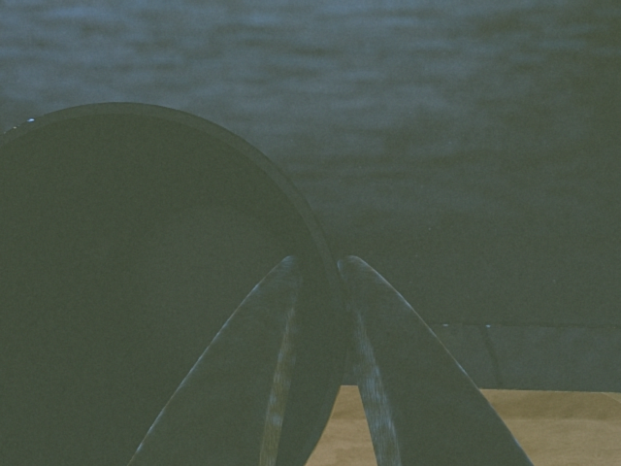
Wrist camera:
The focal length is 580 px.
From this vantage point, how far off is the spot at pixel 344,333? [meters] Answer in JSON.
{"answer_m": 0.105}
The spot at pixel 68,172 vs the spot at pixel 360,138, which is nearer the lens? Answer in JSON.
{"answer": "spot at pixel 68,172"}
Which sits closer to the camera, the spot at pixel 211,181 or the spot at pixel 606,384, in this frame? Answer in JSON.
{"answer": "spot at pixel 211,181"}
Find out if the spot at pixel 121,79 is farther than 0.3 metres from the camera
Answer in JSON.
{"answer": false}
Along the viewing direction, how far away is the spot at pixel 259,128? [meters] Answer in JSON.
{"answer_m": 0.227}
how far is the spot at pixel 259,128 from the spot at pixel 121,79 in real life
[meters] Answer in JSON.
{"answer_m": 0.058}
